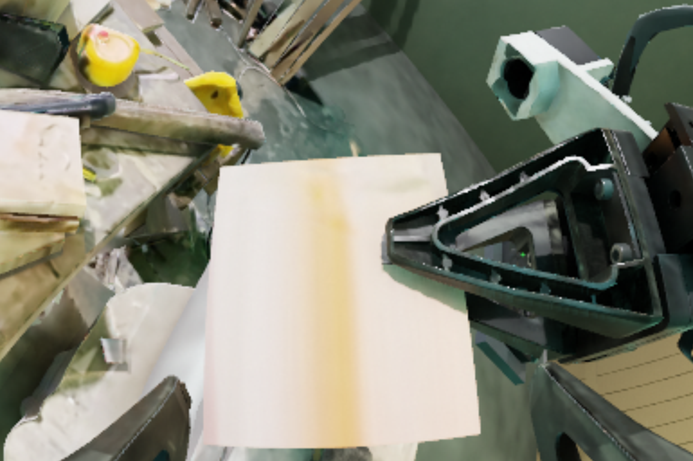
Input: Are you pointing at the spot at pixel [549, 308] closely enough that the miss is under 2.2 centimetres? True or false?
Output: False
Input: Per the end effector's camera, does it need to go up or down to point at the pale wooden block located at [281, 308]?
Output: up
Input: Along the approach axis only, how far from the fingertips to the pale wooden block located at [281, 308] in centimetres? Digits only.
Output: 2.0
